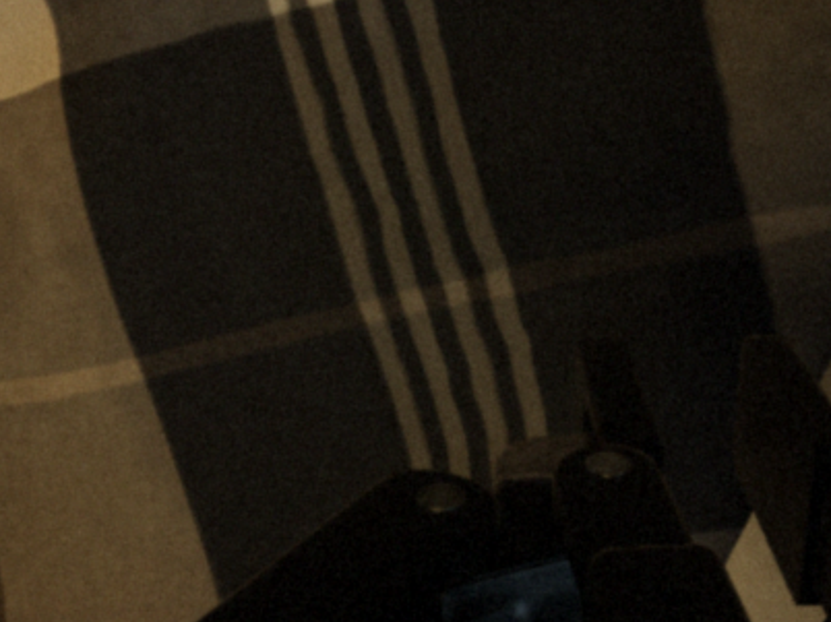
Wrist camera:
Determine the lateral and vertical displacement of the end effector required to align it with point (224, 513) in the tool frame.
Needs 98 mm left and 95 mm down to point at point (224, 513).
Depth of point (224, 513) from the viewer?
320 mm.
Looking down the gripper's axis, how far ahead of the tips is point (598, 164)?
Close to 116 mm.
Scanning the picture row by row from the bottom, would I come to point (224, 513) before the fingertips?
Yes.
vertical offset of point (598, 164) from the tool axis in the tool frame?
Moving 5 mm up aligns it.
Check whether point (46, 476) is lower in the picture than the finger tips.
Yes.
